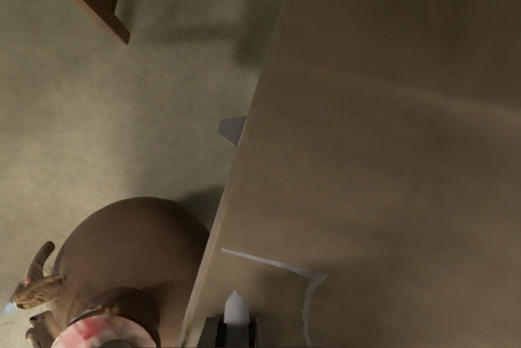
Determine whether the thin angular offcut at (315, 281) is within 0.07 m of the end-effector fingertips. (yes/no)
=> yes
